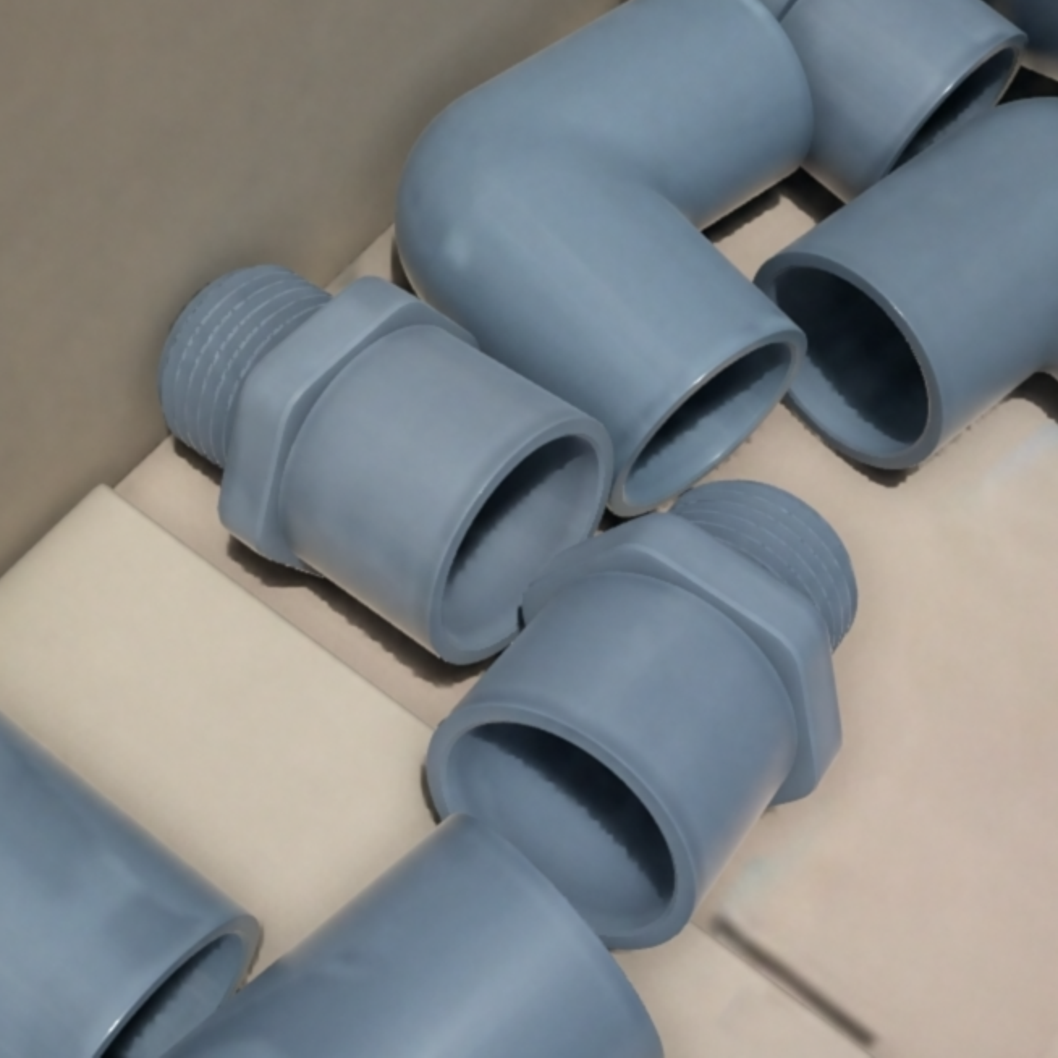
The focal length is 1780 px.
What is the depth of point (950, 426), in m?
0.17
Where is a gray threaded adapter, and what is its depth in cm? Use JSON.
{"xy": [405, 516], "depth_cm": 15.4}
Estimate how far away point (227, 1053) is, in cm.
13.0
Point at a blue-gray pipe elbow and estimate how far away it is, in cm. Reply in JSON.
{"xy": [1039, 245], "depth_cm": 17.6}
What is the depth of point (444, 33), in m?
0.19
